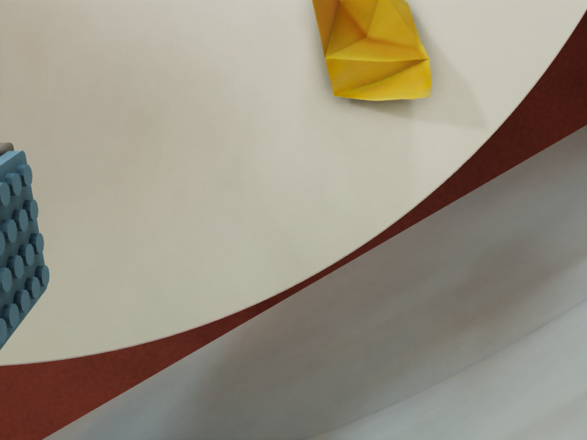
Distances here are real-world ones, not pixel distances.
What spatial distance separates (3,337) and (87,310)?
0.32m

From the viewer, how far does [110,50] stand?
1.230ft

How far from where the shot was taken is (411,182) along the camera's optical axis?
0.39 metres

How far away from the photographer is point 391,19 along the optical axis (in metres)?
0.37

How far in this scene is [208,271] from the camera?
39.0 cm

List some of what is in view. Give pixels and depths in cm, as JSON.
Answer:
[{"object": "yellow folded paper", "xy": [368, 46], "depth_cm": 36.0}]

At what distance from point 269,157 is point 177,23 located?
3.46 inches

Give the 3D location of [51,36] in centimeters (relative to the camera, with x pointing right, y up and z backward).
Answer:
(-13.1, 9.9, -37.3)

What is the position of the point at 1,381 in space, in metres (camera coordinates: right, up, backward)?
(-0.487, -0.270, -1.147)

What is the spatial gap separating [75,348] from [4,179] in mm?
322

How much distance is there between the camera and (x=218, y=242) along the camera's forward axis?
38.9 cm

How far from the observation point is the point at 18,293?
9.4 cm

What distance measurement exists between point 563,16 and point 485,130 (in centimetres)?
7.5

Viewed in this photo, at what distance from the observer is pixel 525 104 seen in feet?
3.69

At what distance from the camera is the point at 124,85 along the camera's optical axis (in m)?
0.38
